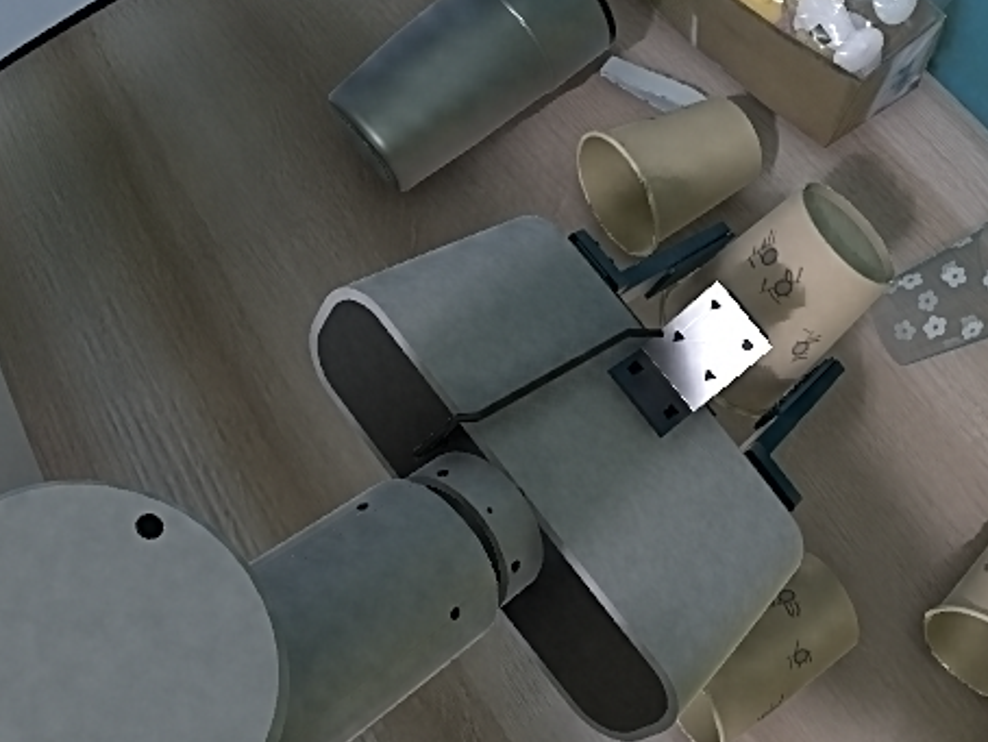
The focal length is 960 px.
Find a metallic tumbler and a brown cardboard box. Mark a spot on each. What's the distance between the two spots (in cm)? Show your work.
Metallic tumbler: pixel (495, 33), depth ≈ 49.6 cm
Brown cardboard box: pixel (725, 27), depth ≈ 53.1 cm
Difference across the image ≈ 14.1 cm
Depth difference = 53.1 − 49.6 = 3.5 cm
Straight-line distance = √(difference across the image² + depth difference²) = √(14.1² + 3.5²) = 14.5 cm
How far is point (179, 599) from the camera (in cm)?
13.3
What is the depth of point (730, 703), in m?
0.371
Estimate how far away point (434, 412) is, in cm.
27.3
